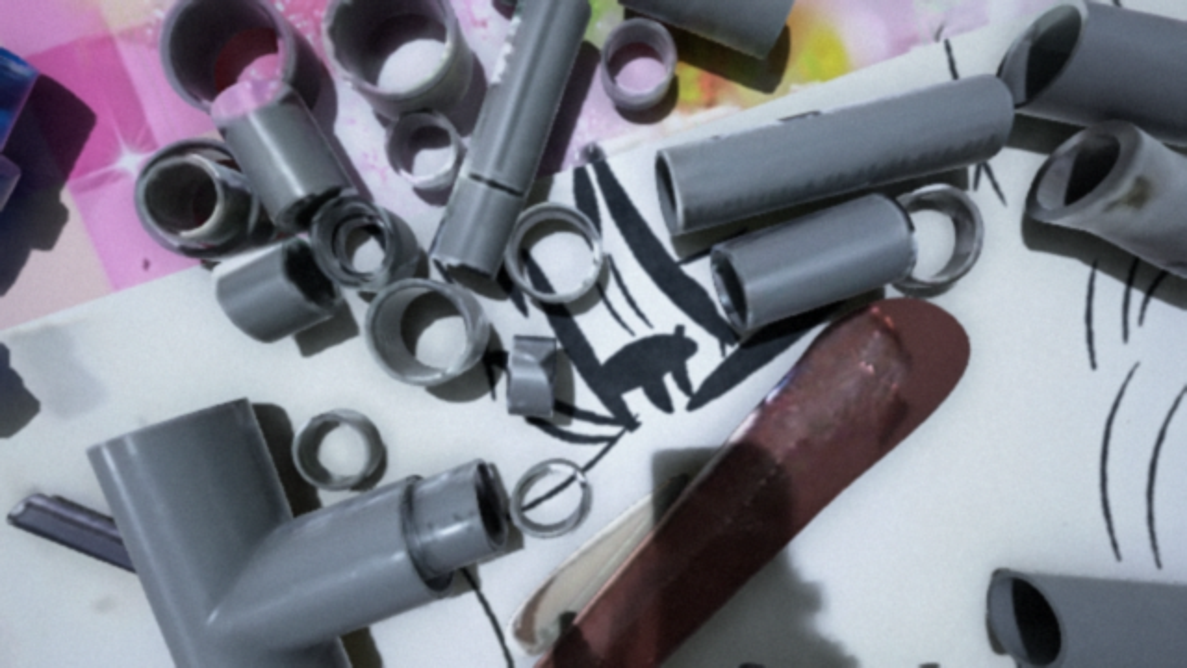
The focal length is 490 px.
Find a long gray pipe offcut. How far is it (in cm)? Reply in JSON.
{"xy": [535, 28], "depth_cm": 12.7}
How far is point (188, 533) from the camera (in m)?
0.118
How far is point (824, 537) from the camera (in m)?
0.156
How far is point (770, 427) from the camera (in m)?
0.140
